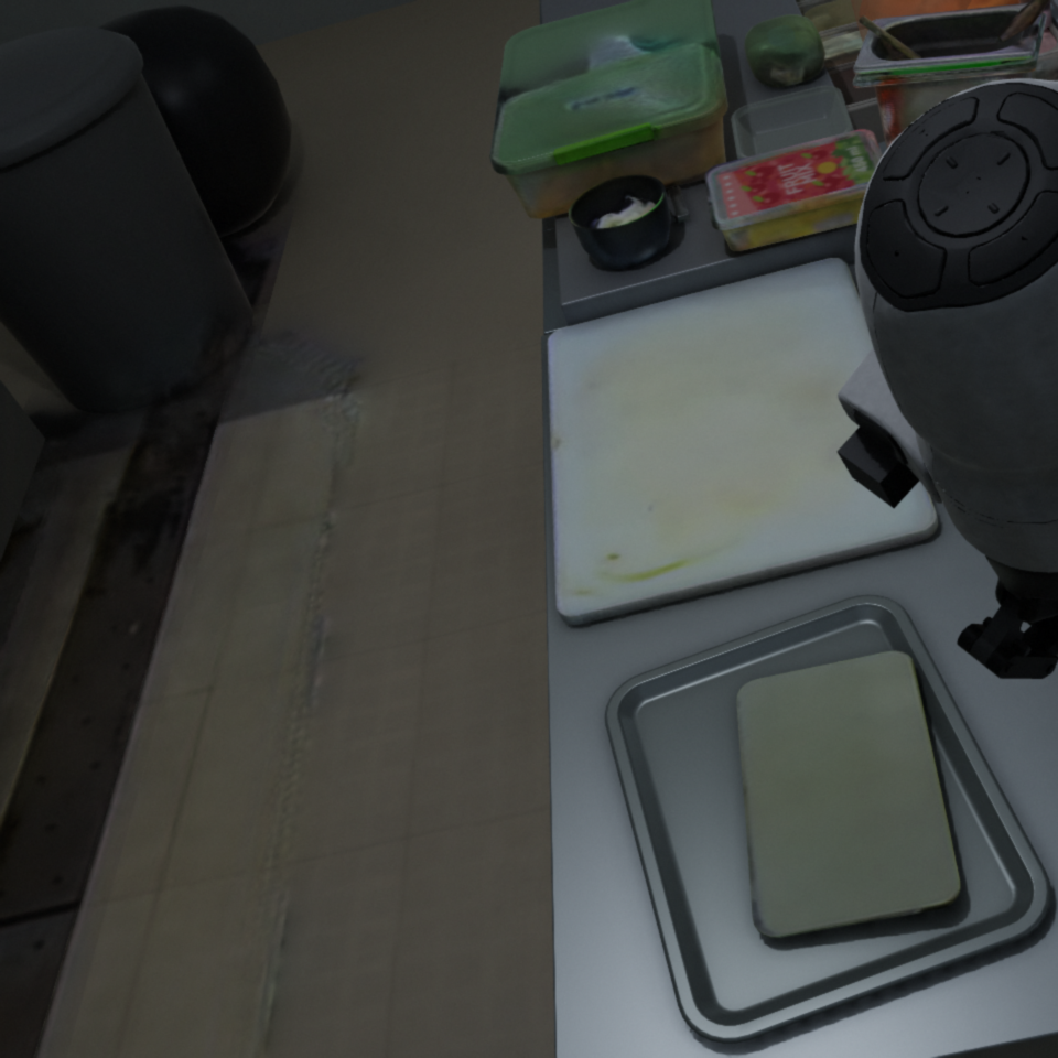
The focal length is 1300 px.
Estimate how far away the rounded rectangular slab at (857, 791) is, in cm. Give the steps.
Actual span ≈ 12.8 cm
Endpoints: (745, 814), (937, 775)
Apparent span = √((937 − 745)² + (814 − 775)²) = 196 px
Distance = focal length × actual span ÷ apparent span = 1300 × 12.8 ÷ 196 = 84.9 cm
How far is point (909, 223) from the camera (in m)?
0.365
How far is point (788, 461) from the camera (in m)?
1.094
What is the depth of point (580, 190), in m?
1.401
